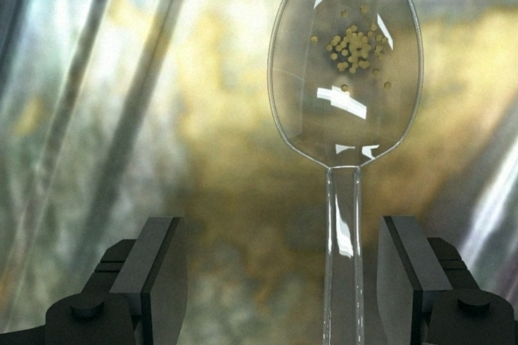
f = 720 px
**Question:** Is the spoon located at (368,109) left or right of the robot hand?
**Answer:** Right

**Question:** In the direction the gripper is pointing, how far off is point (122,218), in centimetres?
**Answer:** Around 2.1 centimetres

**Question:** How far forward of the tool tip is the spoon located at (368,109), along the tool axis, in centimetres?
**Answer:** Around 1.9 centimetres

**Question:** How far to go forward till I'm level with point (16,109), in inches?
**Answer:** Around 0.8 inches

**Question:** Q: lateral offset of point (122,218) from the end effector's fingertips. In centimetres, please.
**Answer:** 3.7 centimetres to the left

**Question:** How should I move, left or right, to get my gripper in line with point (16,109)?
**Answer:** Left

